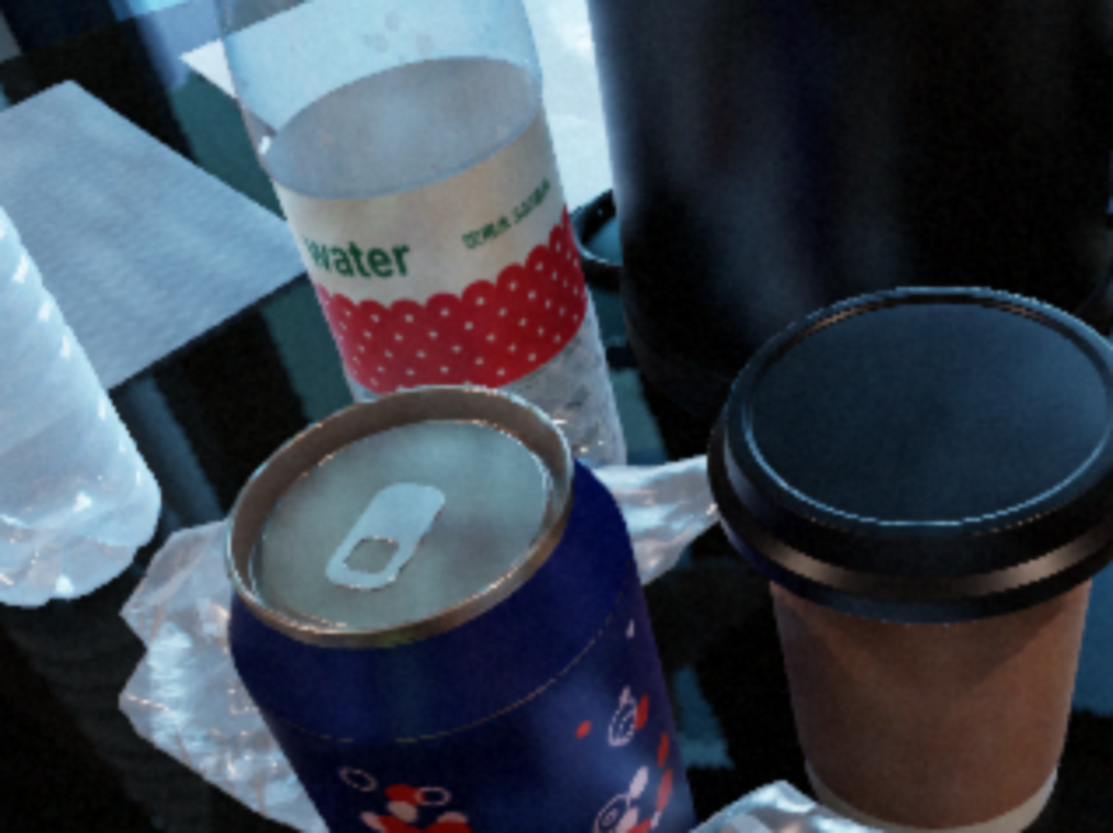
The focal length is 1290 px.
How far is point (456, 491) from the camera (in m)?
0.199
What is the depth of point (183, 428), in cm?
42.5
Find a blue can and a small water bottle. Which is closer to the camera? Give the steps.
Blue can: pixel (414, 705), depth: about 18.1 cm
Small water bottle: pixel (68, 488), depth: about 34.9 cm
Depths: 18.1 < 34.9
Answer: blue can
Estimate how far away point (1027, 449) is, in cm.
20.2
